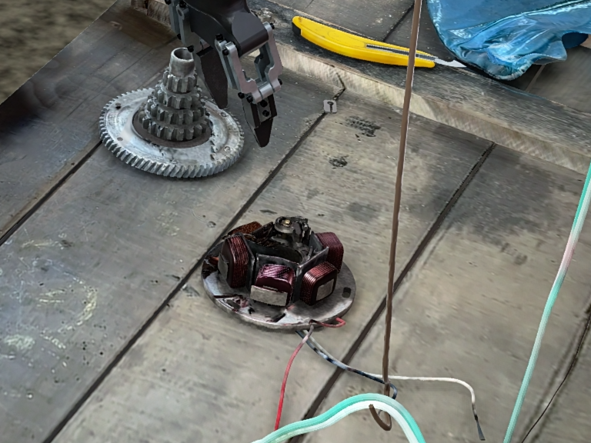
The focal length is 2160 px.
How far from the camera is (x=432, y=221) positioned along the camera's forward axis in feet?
5.768

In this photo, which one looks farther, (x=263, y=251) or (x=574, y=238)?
(x=263, y=251)

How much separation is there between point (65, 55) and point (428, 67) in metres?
0.320

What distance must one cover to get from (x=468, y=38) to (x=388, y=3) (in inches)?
3.94

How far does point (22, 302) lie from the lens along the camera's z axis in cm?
159.4

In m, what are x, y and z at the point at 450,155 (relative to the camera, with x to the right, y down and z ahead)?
(0.133, -0.056, 1.843)

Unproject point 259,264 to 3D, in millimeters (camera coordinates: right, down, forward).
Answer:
(-27, 33, 1616)

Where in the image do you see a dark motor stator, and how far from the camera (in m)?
[305,284], 1.612 m

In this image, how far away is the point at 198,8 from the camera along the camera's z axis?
153.1 centimetres

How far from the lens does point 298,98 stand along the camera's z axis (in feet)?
6.188

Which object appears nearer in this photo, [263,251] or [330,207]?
[263,251]

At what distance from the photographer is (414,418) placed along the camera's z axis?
5.086 feet

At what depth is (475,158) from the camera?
1.844 metres

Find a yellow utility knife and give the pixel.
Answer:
[325, 36]

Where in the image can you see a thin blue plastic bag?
(489,30)

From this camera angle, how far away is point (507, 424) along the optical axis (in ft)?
5.112

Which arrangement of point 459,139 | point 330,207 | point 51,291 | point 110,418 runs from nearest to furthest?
point 110,418, point 51,291, point 330,207, point 459,139

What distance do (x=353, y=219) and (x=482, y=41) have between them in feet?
1.030

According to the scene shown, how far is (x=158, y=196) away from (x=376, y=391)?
10.86 inches

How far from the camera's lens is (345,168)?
1.804 m
